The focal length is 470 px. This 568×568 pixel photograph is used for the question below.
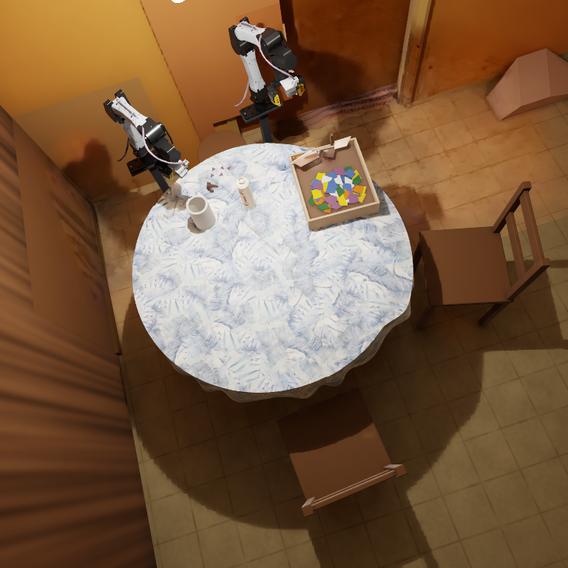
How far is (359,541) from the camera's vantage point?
232.4 cm

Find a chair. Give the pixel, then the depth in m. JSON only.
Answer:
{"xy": [343, 438], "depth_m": 2.074}

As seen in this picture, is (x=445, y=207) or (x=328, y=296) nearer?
(x=328, y=296)

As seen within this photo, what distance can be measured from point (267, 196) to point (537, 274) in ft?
3.942

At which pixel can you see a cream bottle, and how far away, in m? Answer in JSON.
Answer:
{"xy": [247, 191], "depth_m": 2.063}

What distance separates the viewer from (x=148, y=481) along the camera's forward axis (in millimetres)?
2521

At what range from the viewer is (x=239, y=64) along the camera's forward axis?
2.480m

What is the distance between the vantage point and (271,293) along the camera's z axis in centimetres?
203.4

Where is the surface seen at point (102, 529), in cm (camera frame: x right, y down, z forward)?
(-75.9, 102.6, 198.0)

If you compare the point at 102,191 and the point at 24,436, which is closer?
the point at 24,436

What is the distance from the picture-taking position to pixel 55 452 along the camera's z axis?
182.1 cm

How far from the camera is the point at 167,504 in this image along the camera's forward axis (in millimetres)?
2471

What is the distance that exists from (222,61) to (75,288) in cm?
140.7

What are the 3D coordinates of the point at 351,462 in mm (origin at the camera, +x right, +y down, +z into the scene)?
(291, 768, 2036)

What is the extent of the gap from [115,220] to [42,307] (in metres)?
1.165

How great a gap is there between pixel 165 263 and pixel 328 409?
3.232 feet

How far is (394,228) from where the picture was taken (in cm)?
210.3

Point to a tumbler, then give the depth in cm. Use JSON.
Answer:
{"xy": [194, 205], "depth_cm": 213.2}

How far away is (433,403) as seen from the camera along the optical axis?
2517mm

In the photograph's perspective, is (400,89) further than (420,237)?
Yes
